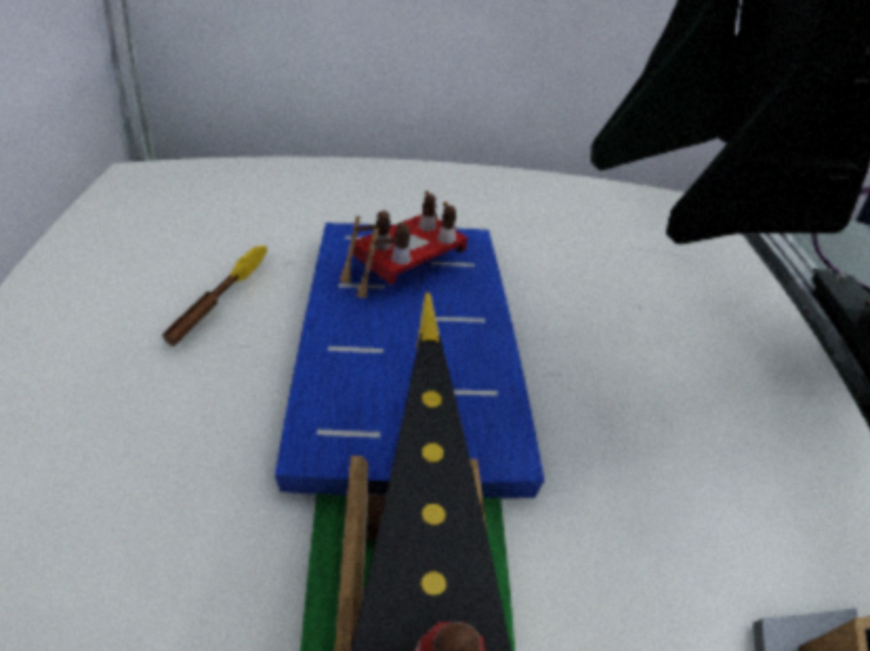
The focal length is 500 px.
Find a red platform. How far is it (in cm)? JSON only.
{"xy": [391, 253], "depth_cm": 30.4}
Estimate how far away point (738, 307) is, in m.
0.347
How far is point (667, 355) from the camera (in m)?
0.305
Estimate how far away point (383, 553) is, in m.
0.134
